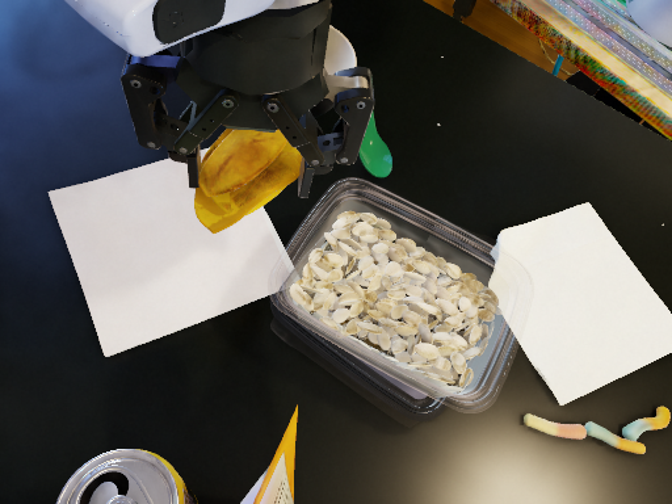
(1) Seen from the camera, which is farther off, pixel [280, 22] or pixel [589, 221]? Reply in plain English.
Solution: That would be pixel [589, 221].
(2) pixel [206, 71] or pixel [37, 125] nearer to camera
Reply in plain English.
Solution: Pixel [206, 71], by the look of it.
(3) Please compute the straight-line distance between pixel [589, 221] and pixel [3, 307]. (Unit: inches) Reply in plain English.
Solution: ~21.6 inches
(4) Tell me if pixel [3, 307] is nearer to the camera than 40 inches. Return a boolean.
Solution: true
